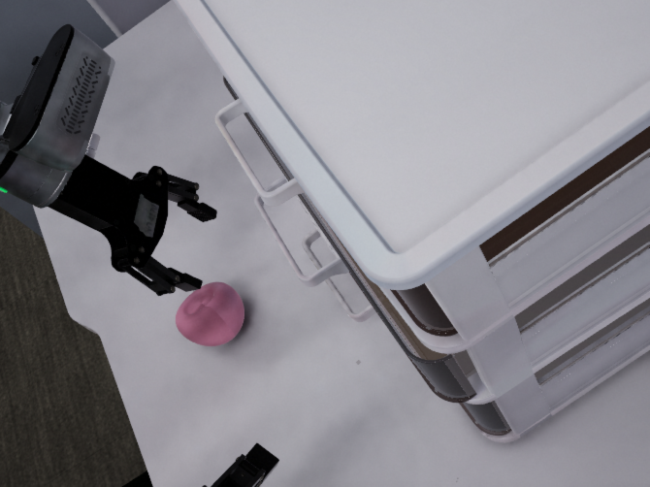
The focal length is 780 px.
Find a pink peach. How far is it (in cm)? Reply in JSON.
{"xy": [210, 317], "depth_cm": 72.4}
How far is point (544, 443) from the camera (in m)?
0.601
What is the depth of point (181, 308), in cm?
75.8
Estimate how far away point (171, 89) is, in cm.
98.8
